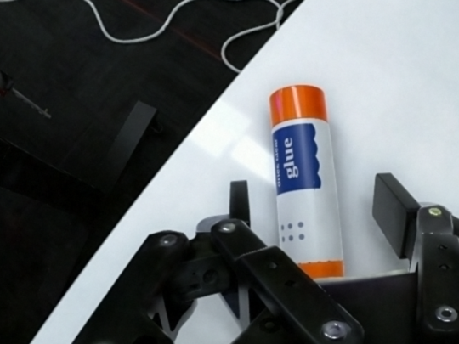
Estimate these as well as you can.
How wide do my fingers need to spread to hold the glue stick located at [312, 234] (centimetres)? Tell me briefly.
Best guess: 2.6 cm.

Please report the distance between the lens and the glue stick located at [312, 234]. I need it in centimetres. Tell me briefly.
It's about 15.8 cm away.

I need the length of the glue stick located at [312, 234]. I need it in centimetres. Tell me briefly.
Maybe 7.8 cm.

